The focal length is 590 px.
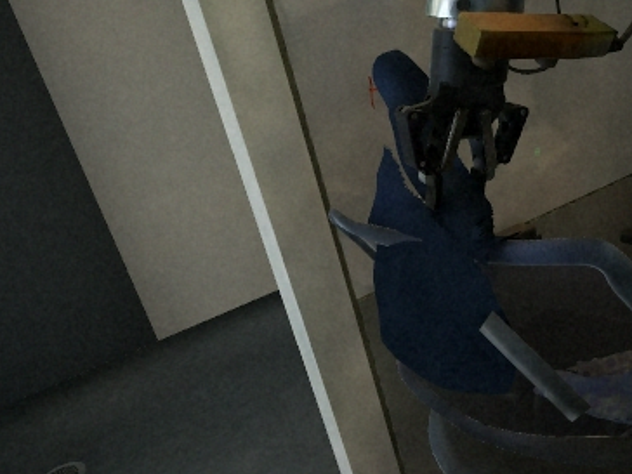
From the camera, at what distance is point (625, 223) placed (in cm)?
137.5

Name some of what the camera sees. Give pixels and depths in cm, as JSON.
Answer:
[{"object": "dark garment", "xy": [452, 327], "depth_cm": 65.5}]

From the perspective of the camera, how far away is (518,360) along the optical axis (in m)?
0.569

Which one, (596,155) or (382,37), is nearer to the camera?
(382,37)

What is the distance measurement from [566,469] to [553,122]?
2.377ft

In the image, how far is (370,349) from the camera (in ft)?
3.850

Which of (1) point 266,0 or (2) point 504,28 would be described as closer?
(2) point 504,28

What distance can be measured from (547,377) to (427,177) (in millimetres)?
227

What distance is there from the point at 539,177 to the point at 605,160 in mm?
193

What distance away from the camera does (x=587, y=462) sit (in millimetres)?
632

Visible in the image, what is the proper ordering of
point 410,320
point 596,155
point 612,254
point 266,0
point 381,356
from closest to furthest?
point 612,254 < point 410,320 < point 266,0 < point 381,356 < point 596,155

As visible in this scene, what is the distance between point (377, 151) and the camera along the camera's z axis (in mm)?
1087

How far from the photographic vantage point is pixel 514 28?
1.529 feet

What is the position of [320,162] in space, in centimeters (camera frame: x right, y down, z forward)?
(1.0, -12.9, 104.9)

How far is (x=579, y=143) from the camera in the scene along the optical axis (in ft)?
4.156

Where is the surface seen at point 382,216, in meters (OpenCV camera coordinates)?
(0.081, -0.024, 0.704)

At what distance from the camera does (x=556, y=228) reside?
1.291 metres

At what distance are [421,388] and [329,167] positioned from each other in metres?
0.425
